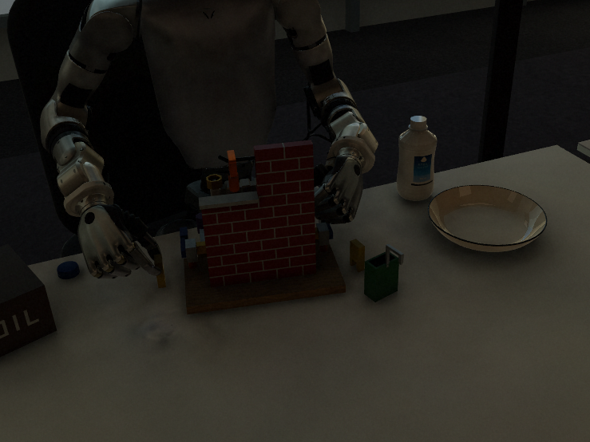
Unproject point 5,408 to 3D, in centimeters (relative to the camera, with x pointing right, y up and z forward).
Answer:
(-33.2, -21.5, 79.9)

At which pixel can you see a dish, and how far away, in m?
(475, 226), 1.073 m

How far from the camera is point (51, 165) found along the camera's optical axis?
1318 mm

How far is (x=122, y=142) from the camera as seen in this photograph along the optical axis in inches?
54.33

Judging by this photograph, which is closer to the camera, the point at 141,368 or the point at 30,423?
the point at 30,423

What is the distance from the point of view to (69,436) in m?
0.762

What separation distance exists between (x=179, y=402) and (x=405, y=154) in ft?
1.821

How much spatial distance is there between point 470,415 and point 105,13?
0.747 metres

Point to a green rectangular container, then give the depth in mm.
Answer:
(376,282), 917 mm

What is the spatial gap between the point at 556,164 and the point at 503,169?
10.6 centimetres

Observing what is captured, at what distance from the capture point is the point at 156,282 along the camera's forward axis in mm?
995

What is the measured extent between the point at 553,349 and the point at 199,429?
1.445 ft

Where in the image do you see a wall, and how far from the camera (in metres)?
(267,253), 0.941 metres

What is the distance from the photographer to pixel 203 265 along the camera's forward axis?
100.1 centimetres

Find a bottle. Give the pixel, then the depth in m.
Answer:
(415, 170), 1.127 m

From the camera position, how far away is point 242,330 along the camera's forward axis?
0.897 metres

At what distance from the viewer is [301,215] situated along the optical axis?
0.919 meters

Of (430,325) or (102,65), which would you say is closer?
(430,325)

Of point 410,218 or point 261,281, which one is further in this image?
point 410,218

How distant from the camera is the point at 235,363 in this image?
0.846 metres

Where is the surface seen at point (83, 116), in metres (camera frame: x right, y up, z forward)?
(-0.345, 0.172, 1.113)
